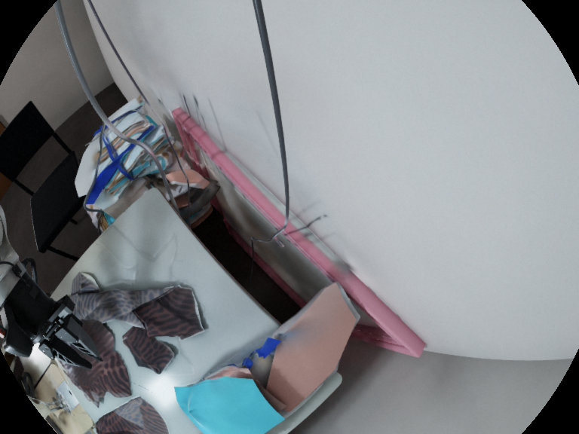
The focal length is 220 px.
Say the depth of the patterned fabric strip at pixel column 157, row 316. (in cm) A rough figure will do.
Around 30 centimeters.
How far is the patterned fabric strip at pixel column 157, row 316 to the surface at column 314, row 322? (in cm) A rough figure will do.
Around 27 centimeters.
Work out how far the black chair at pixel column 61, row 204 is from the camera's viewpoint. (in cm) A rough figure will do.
Around 62 centimeters.
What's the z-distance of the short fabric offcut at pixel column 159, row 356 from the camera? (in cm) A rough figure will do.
Around 28 centimeters.
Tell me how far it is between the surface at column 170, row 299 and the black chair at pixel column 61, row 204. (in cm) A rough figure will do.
Around 92 centimeters.
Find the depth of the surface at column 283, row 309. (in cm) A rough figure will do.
Around 103 centimeters.
